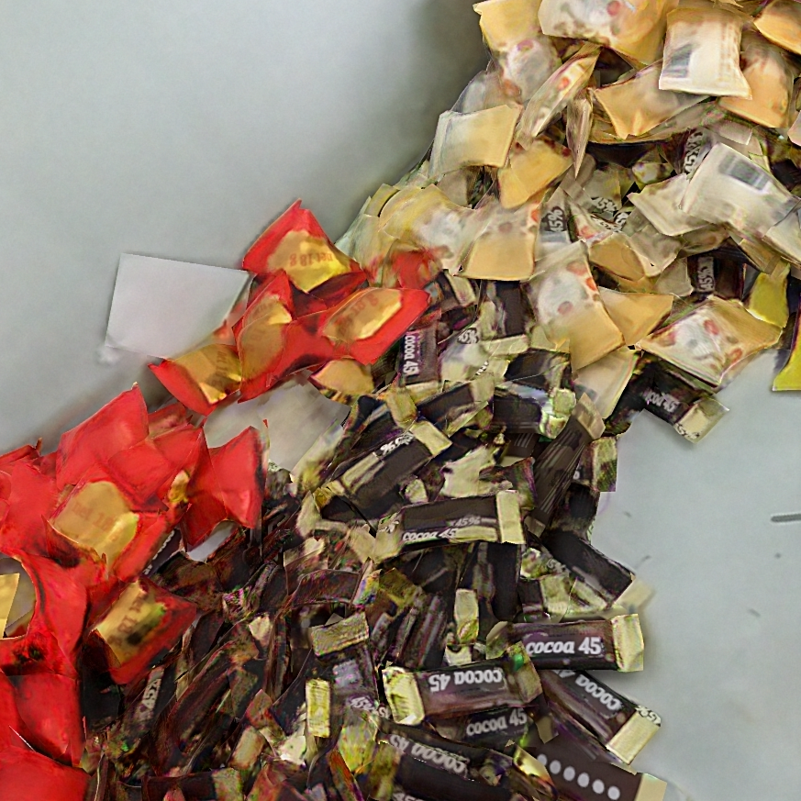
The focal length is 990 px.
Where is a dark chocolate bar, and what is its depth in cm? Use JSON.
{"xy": [563, 646], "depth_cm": 42.8}
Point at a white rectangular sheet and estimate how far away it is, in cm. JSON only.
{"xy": [179, 295], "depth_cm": 61.0}
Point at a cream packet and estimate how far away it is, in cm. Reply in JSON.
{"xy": [691, 30], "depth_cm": 50.2}
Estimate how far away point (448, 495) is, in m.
0.47
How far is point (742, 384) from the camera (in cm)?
48.2
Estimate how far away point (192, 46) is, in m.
0.56
